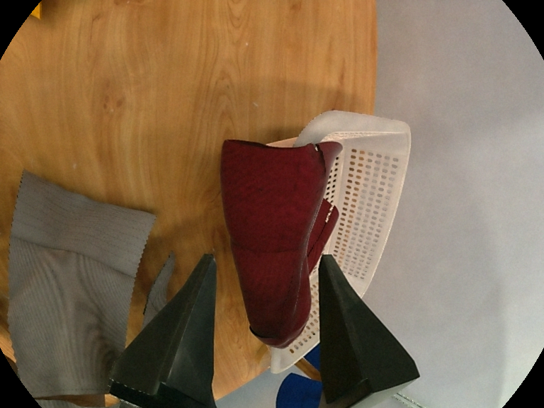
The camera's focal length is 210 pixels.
farther-by the white plastic basket at pixel [372, 127] vs the dark red hat at pixel [276, 201] (cm) = 6
nearer to lens (the surface at [408, 180] / the surface at [139, 70]) = surface at [139, 70]
closest to lens, the surface at [242, 348] or the surface at [300, 236] = surface at [300, 236]
farther of the surface at [210, 354] and the surface at [404, 262] = surface at [404, 262]
depth reading for the surface at [137, 213] (cm) = 14
Distance (the white plastic basket at pixel [372, 127], the surface at [137, 213]) (cm) = 20
